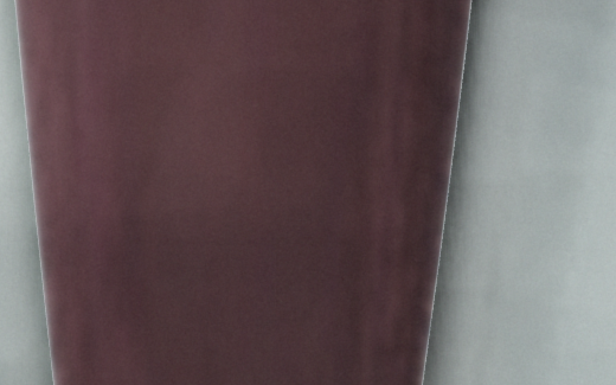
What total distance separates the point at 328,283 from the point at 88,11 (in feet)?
0.043

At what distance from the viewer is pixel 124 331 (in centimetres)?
4.9

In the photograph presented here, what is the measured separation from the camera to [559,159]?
0.164ft

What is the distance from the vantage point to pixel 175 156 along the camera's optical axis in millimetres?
45

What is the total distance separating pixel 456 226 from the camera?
2.05 inches

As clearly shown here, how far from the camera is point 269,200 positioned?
0.148 feet

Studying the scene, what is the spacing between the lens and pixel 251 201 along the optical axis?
0.045m

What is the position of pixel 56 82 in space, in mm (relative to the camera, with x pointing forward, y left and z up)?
(44, 9, 4)

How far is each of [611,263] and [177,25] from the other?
0.070 ft

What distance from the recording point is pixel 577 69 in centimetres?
4.8

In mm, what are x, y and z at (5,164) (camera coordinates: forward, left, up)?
(52, 13, 1)

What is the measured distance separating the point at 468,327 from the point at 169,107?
0.060 ft

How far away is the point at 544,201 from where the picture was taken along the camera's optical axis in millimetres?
51

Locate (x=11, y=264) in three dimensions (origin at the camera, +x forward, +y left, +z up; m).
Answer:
(0.055, 0.013, -0.003)

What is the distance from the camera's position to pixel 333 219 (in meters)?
0.045
